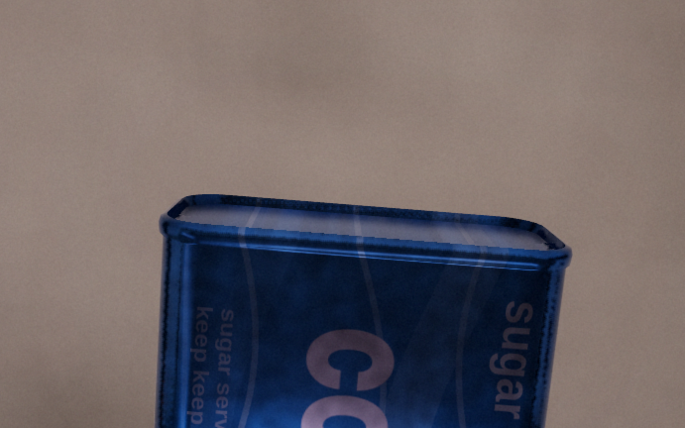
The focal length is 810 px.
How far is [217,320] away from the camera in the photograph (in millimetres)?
76

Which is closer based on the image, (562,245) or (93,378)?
(562,245)

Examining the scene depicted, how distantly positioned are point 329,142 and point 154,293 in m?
0.059

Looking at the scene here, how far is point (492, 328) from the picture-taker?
0.076 meters

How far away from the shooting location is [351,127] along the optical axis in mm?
199

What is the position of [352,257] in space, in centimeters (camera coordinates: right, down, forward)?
(0.1, 0.4, 7.4)

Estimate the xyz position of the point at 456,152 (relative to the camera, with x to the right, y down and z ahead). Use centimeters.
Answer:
(2.8, -1.5, 20.0)

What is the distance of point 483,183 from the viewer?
0.662 ft

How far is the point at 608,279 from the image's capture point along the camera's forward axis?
0.206 m

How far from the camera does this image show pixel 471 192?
20.2 cm

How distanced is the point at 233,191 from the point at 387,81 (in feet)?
0.154

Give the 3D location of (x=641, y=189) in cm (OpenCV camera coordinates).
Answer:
(7.4, -0.6, 20.2)

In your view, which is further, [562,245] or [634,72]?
[634,72]

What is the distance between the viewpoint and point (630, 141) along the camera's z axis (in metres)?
0.200

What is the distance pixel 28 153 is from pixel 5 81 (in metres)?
0.018

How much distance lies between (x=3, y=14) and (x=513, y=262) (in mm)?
163

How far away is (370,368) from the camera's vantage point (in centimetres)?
7.7

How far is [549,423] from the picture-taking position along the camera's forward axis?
8.40 inches

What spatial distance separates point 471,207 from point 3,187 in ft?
0.385

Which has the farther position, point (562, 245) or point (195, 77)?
point (195, 77)
